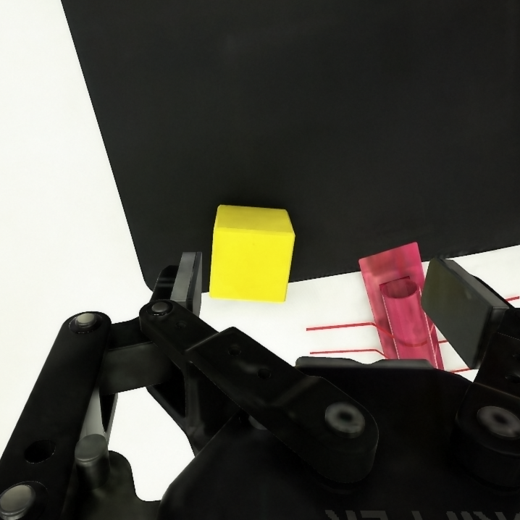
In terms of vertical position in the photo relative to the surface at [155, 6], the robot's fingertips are further down.
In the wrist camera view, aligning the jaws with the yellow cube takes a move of 2 cm to the left and 5 cm down.
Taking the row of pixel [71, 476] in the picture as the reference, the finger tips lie above it.
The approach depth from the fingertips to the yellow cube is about 8 cm.
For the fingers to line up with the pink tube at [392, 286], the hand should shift 9 cm to the right.
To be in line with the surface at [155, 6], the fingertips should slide 8 cm to the left.
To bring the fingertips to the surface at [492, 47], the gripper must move 13 cm to the right, 8 cm up and 13 cm forward.
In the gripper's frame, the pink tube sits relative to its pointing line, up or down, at 8 cm down.
